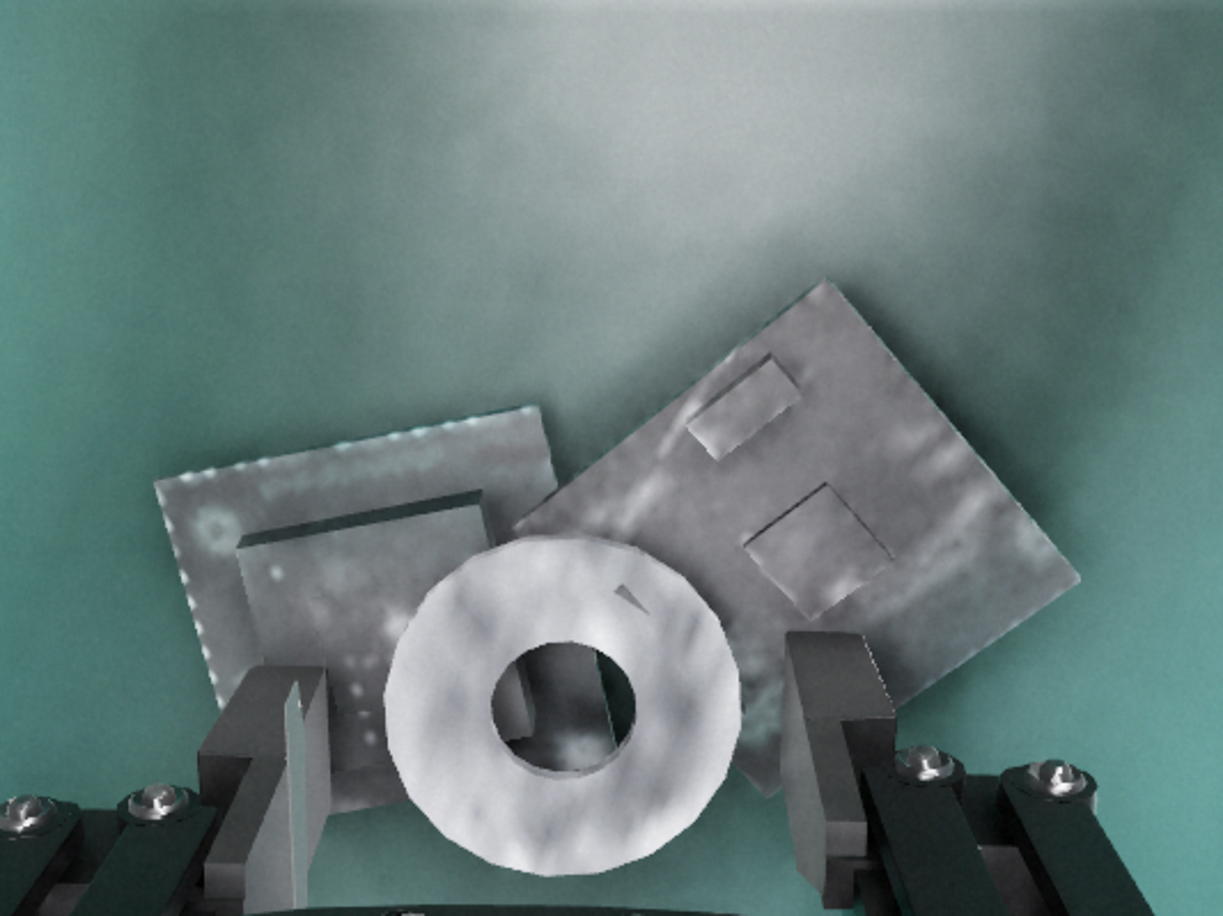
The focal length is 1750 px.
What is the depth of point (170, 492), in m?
0.169
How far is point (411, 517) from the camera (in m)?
0.165
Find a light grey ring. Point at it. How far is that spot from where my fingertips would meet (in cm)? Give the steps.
Where the fingertips would meet: pixel (553, 724), depth ≈ 16.8 cm
Light grey ring: pixel (423, 699), depth ≈ 16.5 cm
Ahead = object depth − fingertip depth = 16.5 − 16.8 = -0.3 cm
Right of the fingertips ≈ -1.2 cm
Down from the fingertips ≈ -0.3 cm
Total distance = √(ahead² + right² + down²) = √((-0.3)² + (-1.2)² + (-0.3)²) = 1.3 cm
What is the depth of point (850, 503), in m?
0.163
